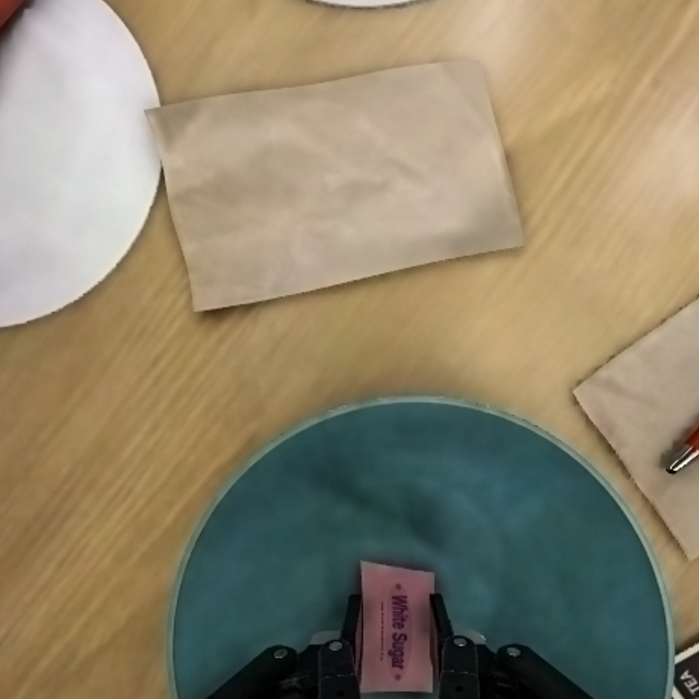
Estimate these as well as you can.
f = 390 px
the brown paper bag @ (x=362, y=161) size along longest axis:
0.167 m.
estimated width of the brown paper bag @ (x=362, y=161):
0.096 m.
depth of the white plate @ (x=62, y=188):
0.190 m.
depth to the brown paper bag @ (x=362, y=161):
0.196 m.
